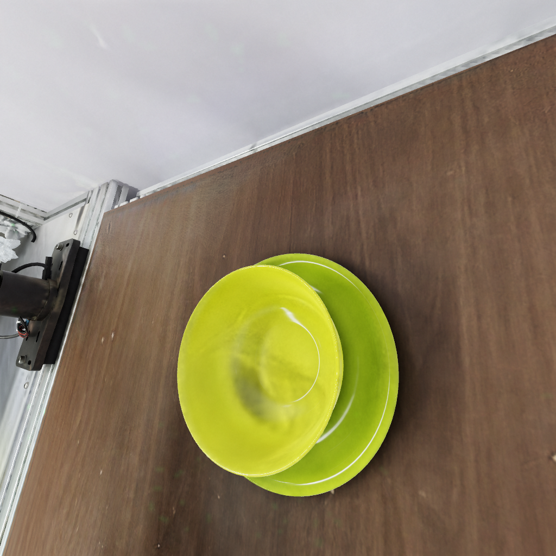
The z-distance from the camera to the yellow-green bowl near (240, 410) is 179 mm.
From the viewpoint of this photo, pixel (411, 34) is 228 mm away.
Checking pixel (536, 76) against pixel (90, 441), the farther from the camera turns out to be pixel (90, 441).
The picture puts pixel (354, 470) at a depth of 136 mm.
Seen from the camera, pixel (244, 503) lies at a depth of 181 mm.
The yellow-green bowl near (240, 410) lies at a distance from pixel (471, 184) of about 208 mm.
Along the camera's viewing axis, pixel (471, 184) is 162 mm out.
